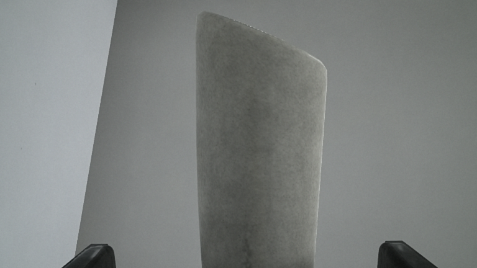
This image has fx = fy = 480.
The knife at 265,179 lies ahead of the gripper tips, along the gripper axis, by 6 mm.
In the camera picture, the jaws need to travel toward the knife at 265,179 by going up.
The lateral shift required before the jaws line up with the knife at 265,179 is 5 mm right.
The horizontal and vertical correction to target point 92,23 is 131 mm left and 32 mm up.
Along where the gripper points, the separation between its tips and point 438,231 is 229 mm.
The left/right gap between the gripper fingers and point 438,231 measures 154 mm right.
The axial distance from the jaws to point 118,77 is 361 mm.
With respect to the gripper tips, the lateral displacement of point 118,77 is 123 mm left.
